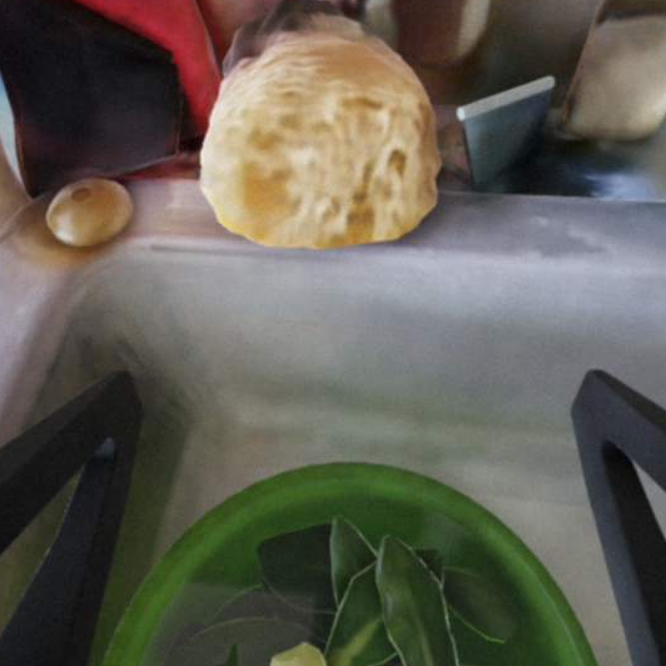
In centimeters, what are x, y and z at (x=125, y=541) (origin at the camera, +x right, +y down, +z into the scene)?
(-9.8, 9.9, 24.5)

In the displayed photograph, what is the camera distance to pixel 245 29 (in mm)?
209

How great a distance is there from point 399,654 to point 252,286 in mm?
156

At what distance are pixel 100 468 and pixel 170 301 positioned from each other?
13.6 cm

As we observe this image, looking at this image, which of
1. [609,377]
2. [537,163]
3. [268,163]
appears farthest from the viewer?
[537,163]

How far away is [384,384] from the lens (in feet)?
0.87

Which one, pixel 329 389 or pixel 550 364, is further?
pixel 329 389

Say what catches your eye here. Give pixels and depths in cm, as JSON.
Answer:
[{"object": "golden-brown sponge", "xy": [357, 163], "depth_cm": 16.3}, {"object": "leafy vegetable leaf", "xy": [368, 640], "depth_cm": 19.7}, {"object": "small amber-beige ball", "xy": [103, 218], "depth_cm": 20.6}]

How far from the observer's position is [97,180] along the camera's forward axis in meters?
0.21

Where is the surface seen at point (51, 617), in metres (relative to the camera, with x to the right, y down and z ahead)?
(-0.051, 0.051, 0.093)

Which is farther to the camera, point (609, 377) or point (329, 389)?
point (329, 389)

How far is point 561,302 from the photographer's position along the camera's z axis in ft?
0.65

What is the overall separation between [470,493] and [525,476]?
0.03m

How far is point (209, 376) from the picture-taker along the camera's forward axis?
282mm

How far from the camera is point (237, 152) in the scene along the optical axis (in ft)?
0.52

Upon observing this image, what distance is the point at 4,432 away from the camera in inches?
6.92

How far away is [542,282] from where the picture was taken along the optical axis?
0.625ft

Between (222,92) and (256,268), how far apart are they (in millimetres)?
68
